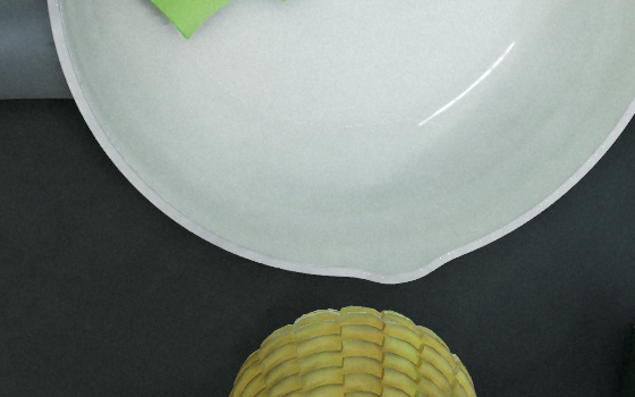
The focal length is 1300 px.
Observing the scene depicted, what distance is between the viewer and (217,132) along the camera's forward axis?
0.261 metres

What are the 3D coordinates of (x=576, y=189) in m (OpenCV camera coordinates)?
(0.058, -0.002, 0.288)

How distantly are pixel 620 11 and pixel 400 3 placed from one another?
0.044 metres

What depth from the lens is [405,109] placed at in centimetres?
27.0

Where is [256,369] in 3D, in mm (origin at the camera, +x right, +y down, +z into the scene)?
(-9, 24, 187)

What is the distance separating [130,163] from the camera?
9.22 inches

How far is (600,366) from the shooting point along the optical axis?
0.306 meters

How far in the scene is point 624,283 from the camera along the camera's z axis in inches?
11.78

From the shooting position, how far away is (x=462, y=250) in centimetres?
25.1

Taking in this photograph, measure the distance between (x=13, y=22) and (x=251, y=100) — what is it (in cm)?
5.7

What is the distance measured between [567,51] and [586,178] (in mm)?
35

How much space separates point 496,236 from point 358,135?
0.124 feet

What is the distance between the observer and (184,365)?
0.286 meters

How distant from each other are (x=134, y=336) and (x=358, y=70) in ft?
0.247

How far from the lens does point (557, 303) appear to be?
298 millimetres

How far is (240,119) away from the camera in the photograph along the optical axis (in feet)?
0.863

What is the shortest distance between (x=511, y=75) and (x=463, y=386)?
0.326 ft

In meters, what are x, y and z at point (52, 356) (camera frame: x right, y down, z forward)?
(-0.057, 0.034, 0.279)
